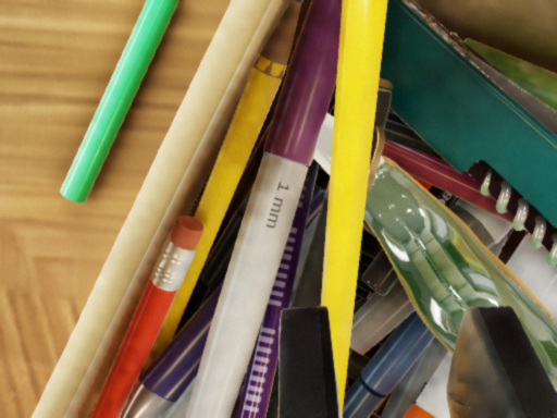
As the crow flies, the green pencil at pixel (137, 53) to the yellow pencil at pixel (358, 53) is 10 cm.
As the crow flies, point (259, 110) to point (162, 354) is 7 cm.
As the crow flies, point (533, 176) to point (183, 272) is 8 cm.
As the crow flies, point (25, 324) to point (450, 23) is 18 cm.
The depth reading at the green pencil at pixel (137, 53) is 18 cm.
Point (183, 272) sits 14 cm from the camera.
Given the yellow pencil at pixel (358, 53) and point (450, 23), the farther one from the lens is point (450, 23).
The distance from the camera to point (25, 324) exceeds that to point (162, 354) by 6 cm.
